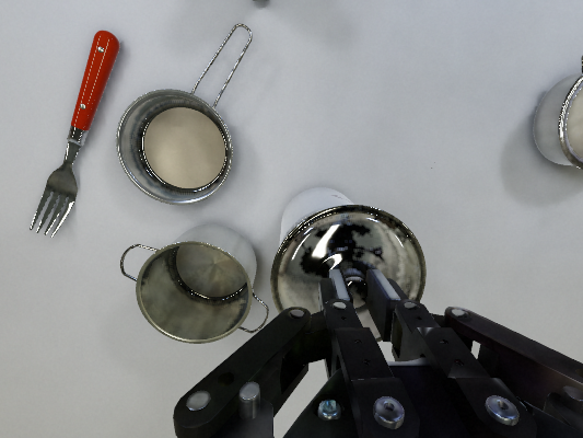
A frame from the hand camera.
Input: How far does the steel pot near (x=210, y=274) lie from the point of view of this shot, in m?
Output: 0.322 m.
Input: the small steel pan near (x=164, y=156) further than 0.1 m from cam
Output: Yes.
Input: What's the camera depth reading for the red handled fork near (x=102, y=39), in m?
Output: 0.254 m.
